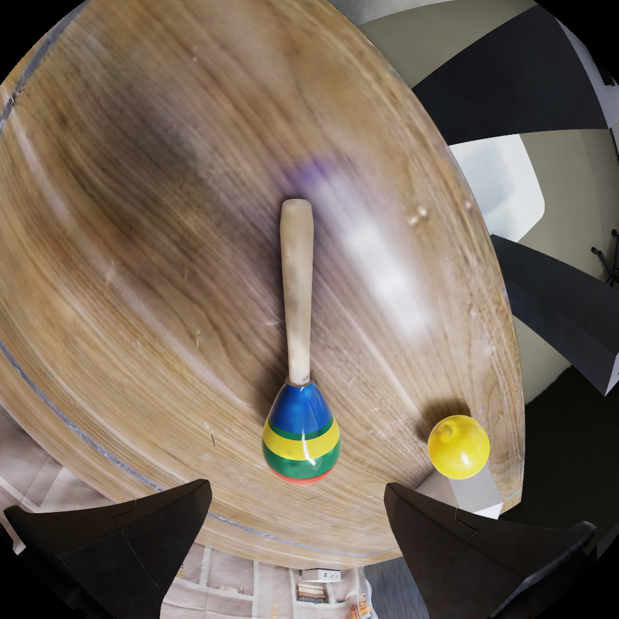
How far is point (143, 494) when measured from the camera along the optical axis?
0.977 ft

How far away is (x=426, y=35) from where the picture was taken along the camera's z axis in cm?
58.6

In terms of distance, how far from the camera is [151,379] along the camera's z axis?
0.184 meters

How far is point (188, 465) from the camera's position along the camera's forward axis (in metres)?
0.241

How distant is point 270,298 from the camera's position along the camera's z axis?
0.512 feet

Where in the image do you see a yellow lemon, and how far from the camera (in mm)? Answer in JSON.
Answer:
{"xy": [451, 438], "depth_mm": 172}

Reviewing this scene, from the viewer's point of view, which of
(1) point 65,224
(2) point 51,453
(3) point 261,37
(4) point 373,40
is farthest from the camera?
(4) point 373,40

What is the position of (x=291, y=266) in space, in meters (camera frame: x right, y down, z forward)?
(-0.009, -0.021, 0.128)

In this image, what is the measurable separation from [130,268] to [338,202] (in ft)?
0.448

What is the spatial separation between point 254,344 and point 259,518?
33.8 centimetres

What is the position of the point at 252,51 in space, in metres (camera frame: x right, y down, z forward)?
(-0.031, -0.141, 0.091)

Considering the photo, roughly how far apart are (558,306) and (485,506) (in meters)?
0.432

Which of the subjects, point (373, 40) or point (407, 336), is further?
point (373, 40)

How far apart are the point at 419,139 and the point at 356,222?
0.063 metres

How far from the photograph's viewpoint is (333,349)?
0.173 meters

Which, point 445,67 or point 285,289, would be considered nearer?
point 285,289

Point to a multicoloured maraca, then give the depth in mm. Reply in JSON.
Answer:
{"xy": [292, 442], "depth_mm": 145}

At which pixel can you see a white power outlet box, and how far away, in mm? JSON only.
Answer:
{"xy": [327, 575], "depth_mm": 563}

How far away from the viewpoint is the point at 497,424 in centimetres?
23.0

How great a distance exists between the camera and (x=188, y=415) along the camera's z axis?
201mm
